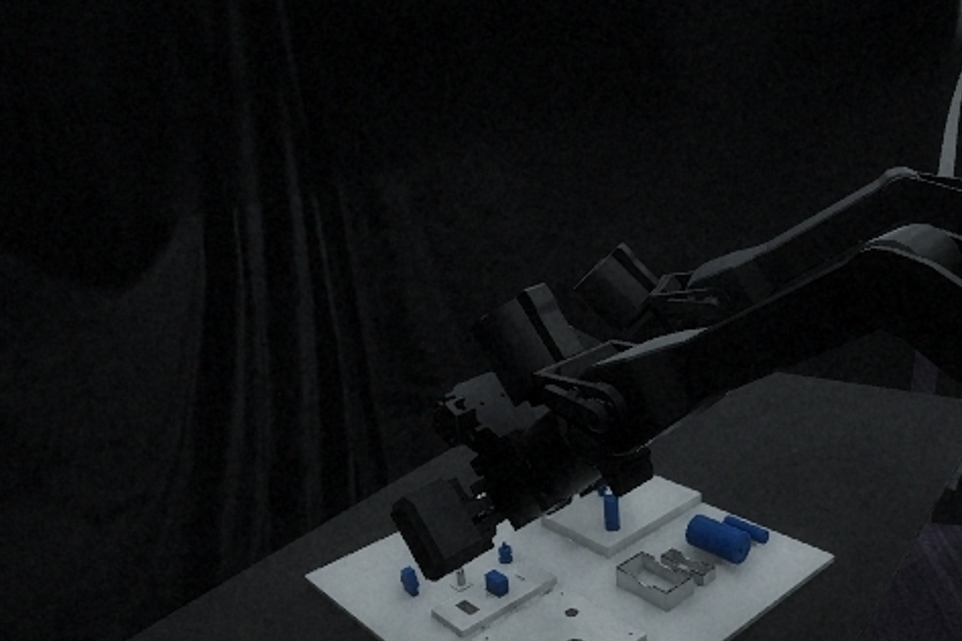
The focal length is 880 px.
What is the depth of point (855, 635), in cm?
77.0
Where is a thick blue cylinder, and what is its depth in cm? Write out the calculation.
Pixel: (702, 528)
Opposite edges: (687, 527), (748, 551)
Size in pixels = sqrt((748 - 687)^2 + (551 - 527)^2) = 66 px
True size ≈ 6.4 cm
Distance = focal length * true size / size in pixels = 880 * 6.4 / 66 = 85.3 cm
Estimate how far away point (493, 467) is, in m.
0.636
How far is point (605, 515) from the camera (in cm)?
92.4
